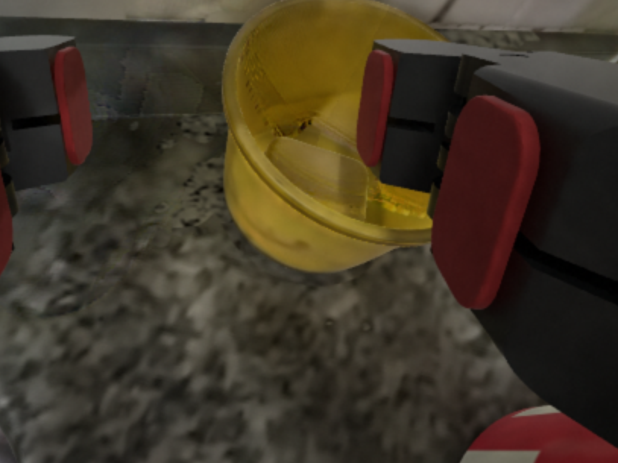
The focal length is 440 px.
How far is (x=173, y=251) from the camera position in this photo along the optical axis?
0.684ft

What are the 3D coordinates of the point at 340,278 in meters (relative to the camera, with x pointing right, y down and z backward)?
(0.014, 0.024, -0.237)

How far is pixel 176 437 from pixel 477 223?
0.155m

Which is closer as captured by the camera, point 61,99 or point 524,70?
point 524,70

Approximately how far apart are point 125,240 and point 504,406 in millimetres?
205

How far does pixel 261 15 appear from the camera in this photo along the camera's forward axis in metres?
0.180

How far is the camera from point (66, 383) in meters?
0.169

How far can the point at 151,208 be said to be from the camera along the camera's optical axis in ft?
0.698

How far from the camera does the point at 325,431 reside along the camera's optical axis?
202mm

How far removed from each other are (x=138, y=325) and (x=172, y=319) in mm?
15

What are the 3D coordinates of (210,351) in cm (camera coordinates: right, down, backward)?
(-4.6, 5.4, -19.6)

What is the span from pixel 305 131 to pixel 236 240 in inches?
3.32

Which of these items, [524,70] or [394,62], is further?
[394,62]

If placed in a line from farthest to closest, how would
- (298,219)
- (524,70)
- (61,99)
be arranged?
1. (298,219)
2. (61,99)
3. (524,70)

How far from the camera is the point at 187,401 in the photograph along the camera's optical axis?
18.4cm

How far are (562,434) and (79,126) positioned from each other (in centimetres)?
20.6

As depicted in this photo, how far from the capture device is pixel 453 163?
0.090 meters

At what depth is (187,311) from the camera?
0.199 m

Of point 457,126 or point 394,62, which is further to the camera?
point 394,62

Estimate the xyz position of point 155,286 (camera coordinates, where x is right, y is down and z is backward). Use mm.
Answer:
(-73, 26, -198)

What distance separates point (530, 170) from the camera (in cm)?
6.7

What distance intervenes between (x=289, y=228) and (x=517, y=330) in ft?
0.379

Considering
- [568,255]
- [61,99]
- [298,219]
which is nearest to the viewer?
[568,255]
